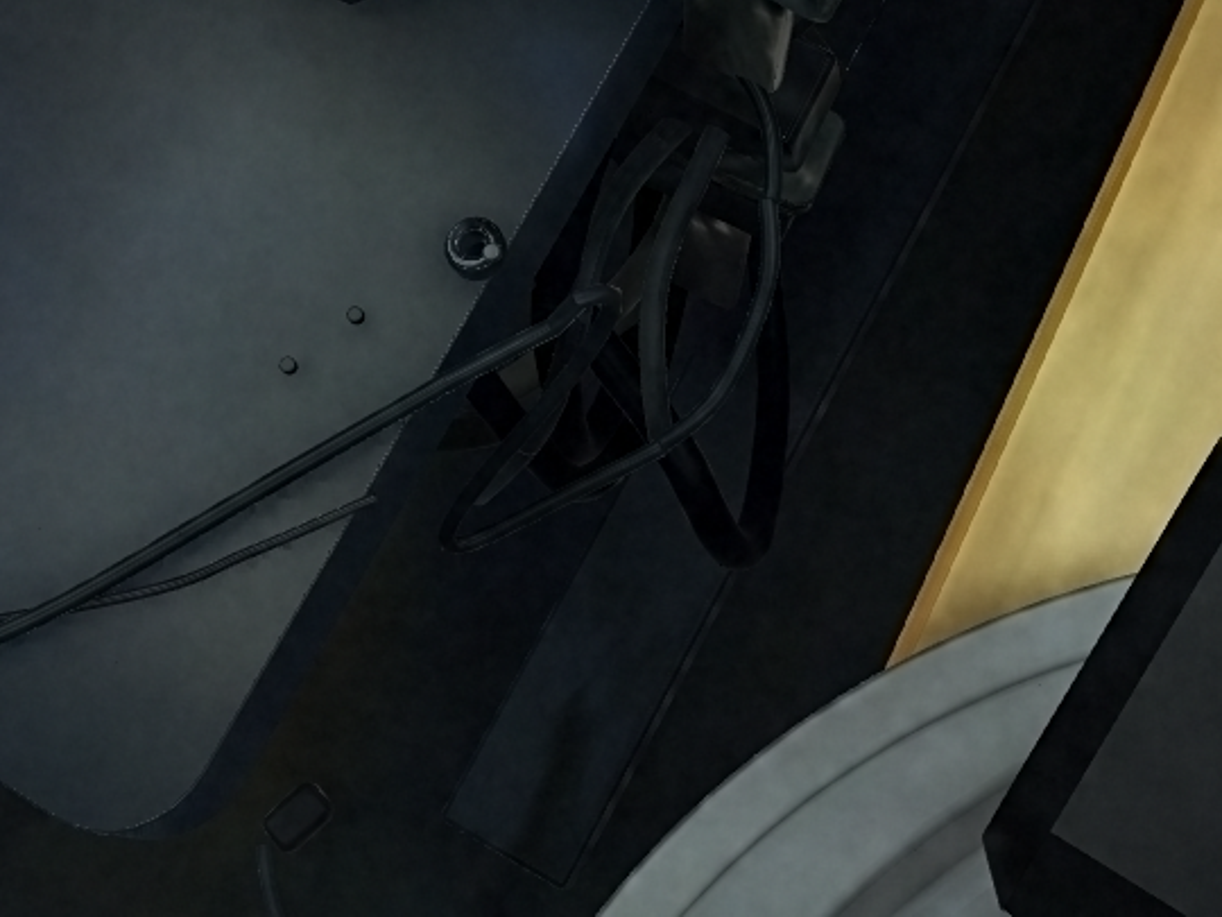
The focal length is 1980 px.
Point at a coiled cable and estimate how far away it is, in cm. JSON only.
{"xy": [704, 524], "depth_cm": 39.3}
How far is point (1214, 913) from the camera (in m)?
0.195
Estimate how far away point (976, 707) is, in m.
0.311
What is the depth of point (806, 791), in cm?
31.1
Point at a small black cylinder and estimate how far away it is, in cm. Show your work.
Position in the image: (476, 232)
Opposite edges: (475, 217), (475, 280)
Apparent size = 280 - 217 = 63 px
Physical size ≈ 1.0 cm
Distance from the camera = focal length × physical size / apparent size = 1980 × 1.0 / 63 = 31.4 cm
